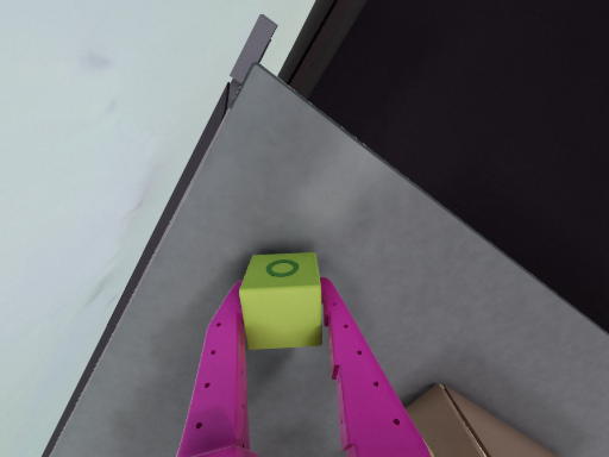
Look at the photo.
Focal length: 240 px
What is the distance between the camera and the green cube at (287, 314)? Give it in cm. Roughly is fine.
9 cm
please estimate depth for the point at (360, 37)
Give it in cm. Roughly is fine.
71 cm
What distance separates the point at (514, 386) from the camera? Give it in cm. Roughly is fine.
17 cm
